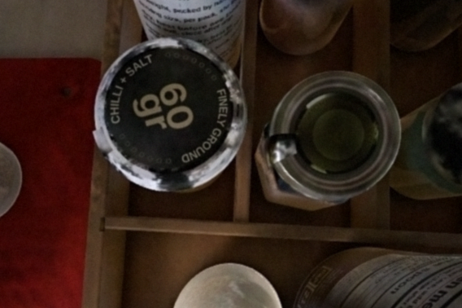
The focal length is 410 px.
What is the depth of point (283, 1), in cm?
19.1
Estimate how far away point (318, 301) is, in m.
0.172
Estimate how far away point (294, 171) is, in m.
0.148
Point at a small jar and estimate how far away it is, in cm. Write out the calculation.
Position in the image: (307, 166)
Opposite edges: (310, 76), (343, 202)
Span in the image = sqrt((343 - 310)**2 + (202 - 76)**2) = 130 px
Actual span ~ 4.9 cm
Distance from the camera = focal length * actual span / span in the image = 410 * 4.9 / 130 = 15.5 cm
